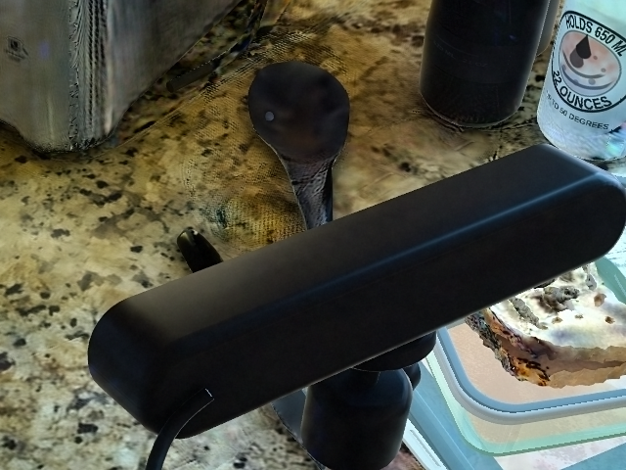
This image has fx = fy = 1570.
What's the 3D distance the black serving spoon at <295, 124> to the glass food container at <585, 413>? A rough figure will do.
Around 32 centimetres, point to point.
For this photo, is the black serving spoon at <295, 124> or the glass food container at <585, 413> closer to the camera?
The glass food container is the nearer one.
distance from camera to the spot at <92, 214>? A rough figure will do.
Estimated at 93 centimetres.
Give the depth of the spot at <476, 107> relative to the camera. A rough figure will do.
Estimated at 101 centimetres.
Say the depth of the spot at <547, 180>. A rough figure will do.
It's roughly 47 centimetres from the lens.
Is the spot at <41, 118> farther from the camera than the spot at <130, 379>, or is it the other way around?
The spot at <41, 118> is more distant.
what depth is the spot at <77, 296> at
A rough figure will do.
That's 89 centimetres.
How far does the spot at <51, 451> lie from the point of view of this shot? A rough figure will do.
Around 81 centimetres.
